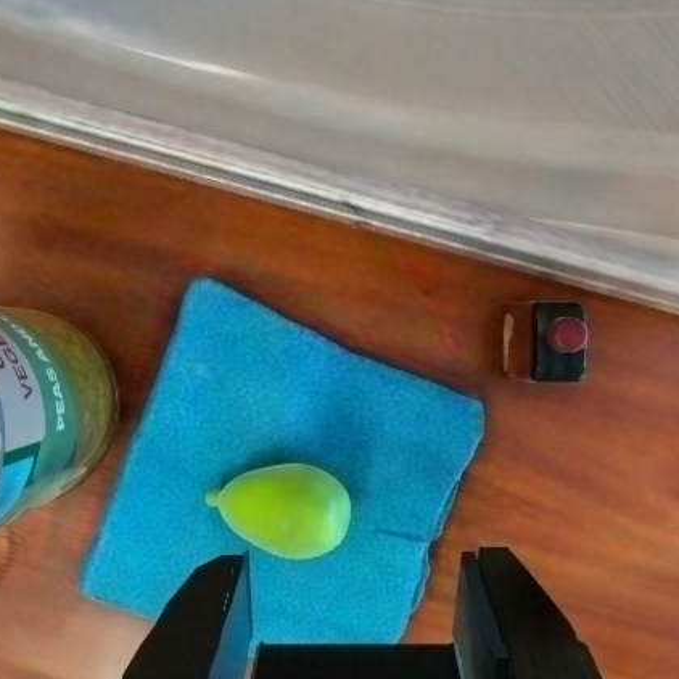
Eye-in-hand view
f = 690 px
How far in front of the end effector tip, along its axis, is the lime-green toy seen at <303, 512>? Reply in plain English.
=> Roughly 29 mm.
Relative to the gripper, how far over to the left or right is the small black bottle seen at <531, 317>? Reply in plain English.
=> 50 mm right, more or less.
Which side would I find the spot at <50, 205> on relative to my fingers, left or right? Reply in plain English.
=> Pretty sure it's left.
What's the hand-relative offset to the spot at <8, 150>? Reply in plain English.
=> The move is 117 mm left, 99 mm up and 101 mm forward.
In the left-right direction, how far is the lime-green toy seen at <303, 512> from the fingers? Reply in plain English.
=> Roughly 14 mm left.
wrist view, how much up or down to line the jaws with the lime-green toy seen at <303, 512>? Reply in plain English.
=> I'd say 3 mm up.
